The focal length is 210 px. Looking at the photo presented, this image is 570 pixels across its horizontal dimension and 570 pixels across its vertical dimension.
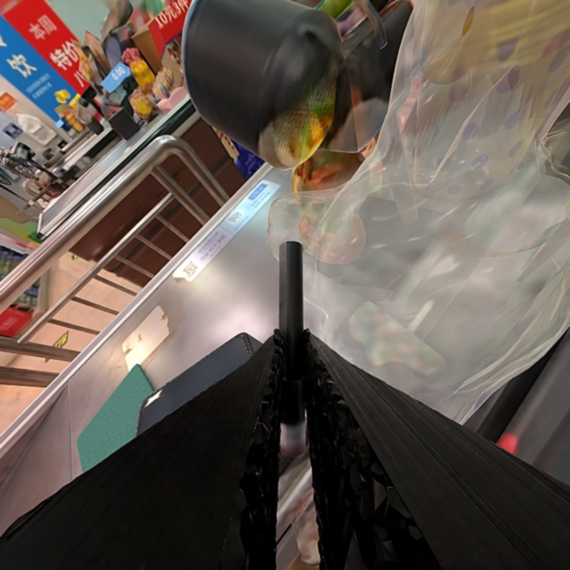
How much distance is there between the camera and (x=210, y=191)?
1206 millimetres

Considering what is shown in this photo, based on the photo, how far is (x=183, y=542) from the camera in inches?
0.66

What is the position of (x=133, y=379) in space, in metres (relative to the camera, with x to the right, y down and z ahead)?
(-0.284, 0.177, 0.398)

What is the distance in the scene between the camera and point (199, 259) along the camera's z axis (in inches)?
20.05

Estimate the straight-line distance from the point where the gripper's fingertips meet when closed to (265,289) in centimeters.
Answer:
29.2

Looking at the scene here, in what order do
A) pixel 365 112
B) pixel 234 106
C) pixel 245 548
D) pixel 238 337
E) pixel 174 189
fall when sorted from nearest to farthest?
pixel 245 548
pixel 234 106
pixel 365 112
pixel 238 337
pixel 174 189

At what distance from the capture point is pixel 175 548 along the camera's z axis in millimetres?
16

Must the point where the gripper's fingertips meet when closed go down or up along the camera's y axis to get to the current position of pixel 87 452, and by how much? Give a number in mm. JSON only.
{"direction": "down", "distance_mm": 257}

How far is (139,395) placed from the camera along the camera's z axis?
374mm

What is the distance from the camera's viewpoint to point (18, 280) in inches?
34.21

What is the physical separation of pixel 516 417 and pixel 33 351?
163.7 centimetres

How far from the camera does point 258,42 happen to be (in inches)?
3.91

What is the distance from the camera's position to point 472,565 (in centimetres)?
1.5

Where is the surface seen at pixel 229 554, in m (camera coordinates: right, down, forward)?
(-0.004, 0.020, 0.016)

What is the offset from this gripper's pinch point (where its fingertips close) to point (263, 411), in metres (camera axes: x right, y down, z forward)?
(-0.007, -0.005, -0.056)

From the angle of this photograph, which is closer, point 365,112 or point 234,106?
point 234,106

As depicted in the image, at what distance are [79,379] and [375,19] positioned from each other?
2.337 ft

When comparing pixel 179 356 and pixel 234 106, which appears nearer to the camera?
pixel 234 106

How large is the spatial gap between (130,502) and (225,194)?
1.405 meters

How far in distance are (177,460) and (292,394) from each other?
0.061 metres

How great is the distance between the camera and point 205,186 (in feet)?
3.883

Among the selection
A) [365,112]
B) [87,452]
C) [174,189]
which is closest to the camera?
[365,112]

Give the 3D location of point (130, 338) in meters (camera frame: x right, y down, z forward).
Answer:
(-0.343, 0.119, 0.470)

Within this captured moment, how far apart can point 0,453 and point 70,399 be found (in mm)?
209

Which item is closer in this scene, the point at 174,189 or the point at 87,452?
the point at 87,452

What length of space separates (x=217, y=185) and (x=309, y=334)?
132.2 cm

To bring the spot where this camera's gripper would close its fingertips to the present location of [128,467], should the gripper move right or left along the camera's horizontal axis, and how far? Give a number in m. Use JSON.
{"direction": "left", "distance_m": 0.021}
